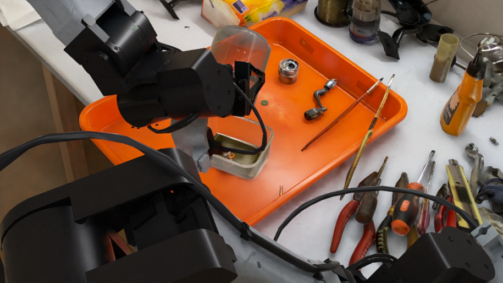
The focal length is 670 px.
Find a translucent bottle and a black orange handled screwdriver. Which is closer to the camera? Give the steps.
Translucent bottle: at (362, 36), depth ~ 116.2 cm
Black orange handled screwdriver: at (404, 210), depth ~ 86.2 cm
Compare the depths: 86.2 < 116.2
Answer: black orange handled screwdriver
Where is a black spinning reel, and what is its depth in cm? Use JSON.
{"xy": [413, 16], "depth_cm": 113.3}
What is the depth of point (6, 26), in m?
1.157
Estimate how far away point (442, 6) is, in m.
1.225
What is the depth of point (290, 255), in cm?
44.7
